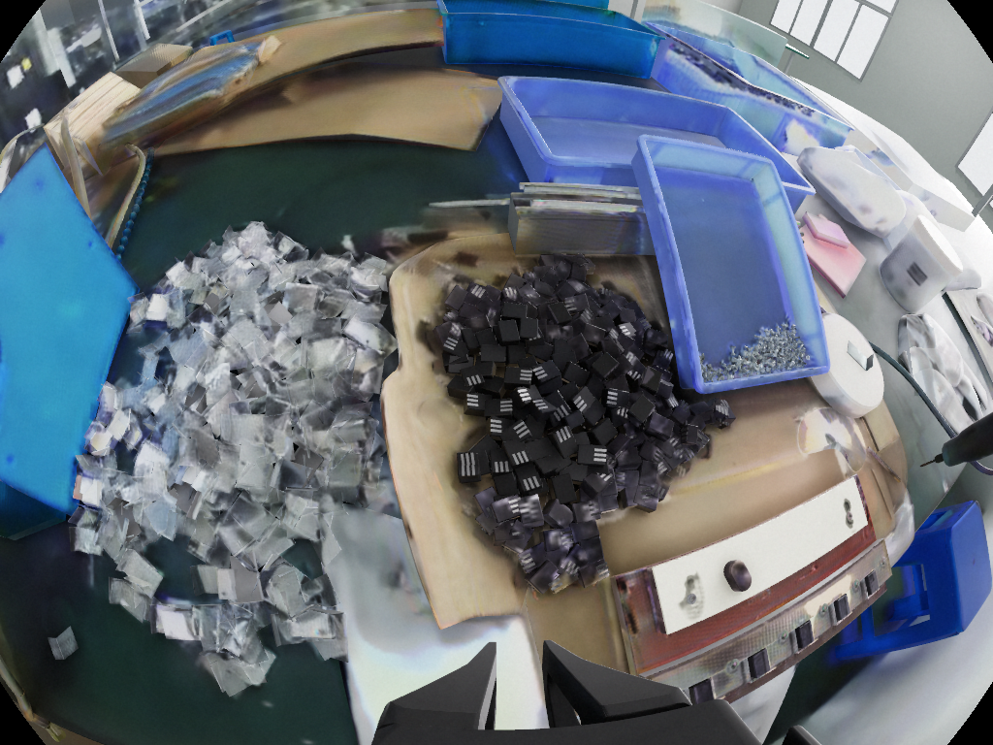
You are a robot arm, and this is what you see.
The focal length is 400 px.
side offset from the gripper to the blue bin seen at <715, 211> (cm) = right: 19.1
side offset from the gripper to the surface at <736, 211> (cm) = right: 21.8
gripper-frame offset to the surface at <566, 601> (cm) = right: 3.3, down: 2.2, forward: 8.5
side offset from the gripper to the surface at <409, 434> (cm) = left: 6.2
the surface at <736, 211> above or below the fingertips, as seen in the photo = above
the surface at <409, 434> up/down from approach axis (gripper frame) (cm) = up: 7.6
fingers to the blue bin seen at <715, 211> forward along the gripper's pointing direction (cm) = 16.4
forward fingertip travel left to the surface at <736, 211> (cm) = 16.7
